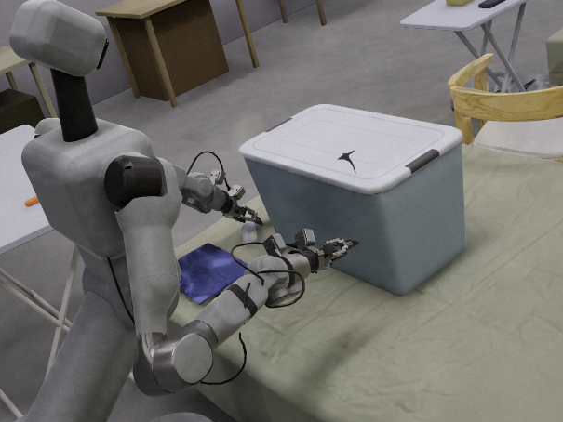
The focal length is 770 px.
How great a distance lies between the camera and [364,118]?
88.09 inches

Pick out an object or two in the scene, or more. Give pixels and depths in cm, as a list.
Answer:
- storage box lid (410,144): 200.5 cm

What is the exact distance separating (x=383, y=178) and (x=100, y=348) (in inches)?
30.46

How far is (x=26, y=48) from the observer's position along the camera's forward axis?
143.2 cm

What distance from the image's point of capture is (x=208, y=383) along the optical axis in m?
1.518

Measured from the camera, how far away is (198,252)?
248.3cm

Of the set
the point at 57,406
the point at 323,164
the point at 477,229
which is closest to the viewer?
the point at 57,406

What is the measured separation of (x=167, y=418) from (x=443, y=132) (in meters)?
1.093

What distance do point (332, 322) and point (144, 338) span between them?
773 mm

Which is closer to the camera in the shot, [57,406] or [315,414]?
[57,406]

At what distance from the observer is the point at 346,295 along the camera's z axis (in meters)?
2.109

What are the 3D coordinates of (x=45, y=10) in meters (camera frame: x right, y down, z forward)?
(-0.437, -0.371, 1.416)

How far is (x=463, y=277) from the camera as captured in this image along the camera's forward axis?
6.707 ft

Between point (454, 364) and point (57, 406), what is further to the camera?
point (454, 364)

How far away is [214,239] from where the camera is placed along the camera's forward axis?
8.482 feet

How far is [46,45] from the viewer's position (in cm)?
142.1

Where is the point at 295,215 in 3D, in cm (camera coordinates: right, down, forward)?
(4.1, 1.2, 224.1)

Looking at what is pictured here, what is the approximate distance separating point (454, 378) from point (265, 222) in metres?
1.004
